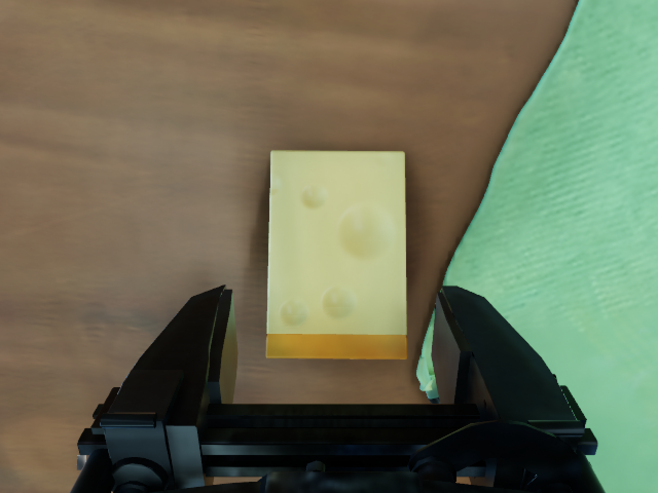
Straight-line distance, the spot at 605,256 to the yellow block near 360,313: 7.8 centimeters.
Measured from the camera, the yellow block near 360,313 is 14.0 centimeters away.
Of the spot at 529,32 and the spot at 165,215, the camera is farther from the spot at 165,215.
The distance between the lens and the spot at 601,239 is 15.7 centimeters.
